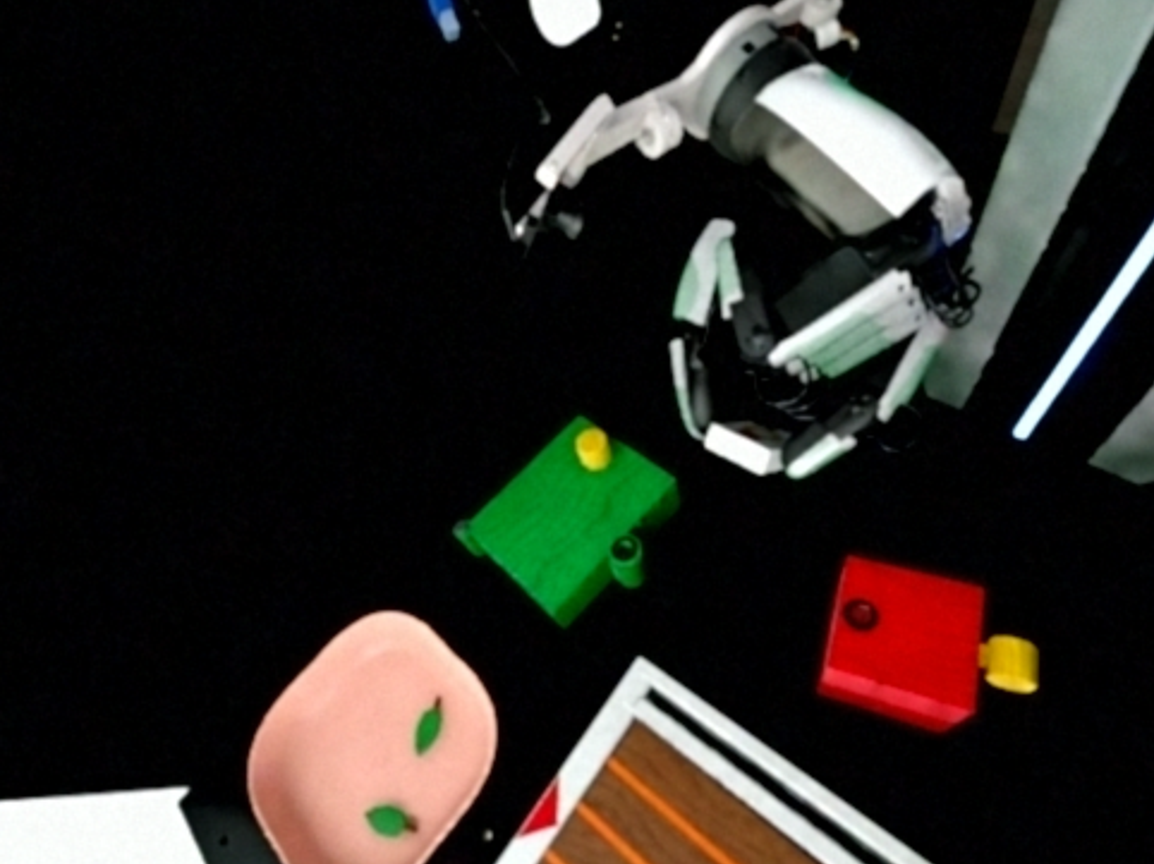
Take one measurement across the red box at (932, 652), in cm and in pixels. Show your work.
True size ≈ 7.2 cm
Endpoints: (916, 724), (950, 579)
Size in pixels = √((950 - 916)² + (724 - 579)²) = 149 px
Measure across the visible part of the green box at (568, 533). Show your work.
True size ≈ 11.0 cm
Endpoints: (518, 583), (645, 457)
Size in pixels = √((645 - 518)² + (583 - 457)²) = 179 px
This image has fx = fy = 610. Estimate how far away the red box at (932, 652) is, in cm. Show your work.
Distance from the camera = focal length × true size / size in pixels = 610 × 7.2 / 149 = 29.5 cm
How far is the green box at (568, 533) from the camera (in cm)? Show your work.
Distance from the camera = focal length × true size / size in pixels = 610 × 11.0 / 179 = 37.5 cm
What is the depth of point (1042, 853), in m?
0.261
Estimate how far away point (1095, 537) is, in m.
0.320
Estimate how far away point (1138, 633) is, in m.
0.294
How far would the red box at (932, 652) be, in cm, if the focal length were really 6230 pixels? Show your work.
Distance from the camera = focal length × true size / size in pixels = 6230 × 7.2 / 149 = 301.0 cm
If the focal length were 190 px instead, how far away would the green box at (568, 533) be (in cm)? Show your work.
Distance from the camera = focal length × true size / size in pixels = 190 × 11.0 / 179 = 11.7 cm
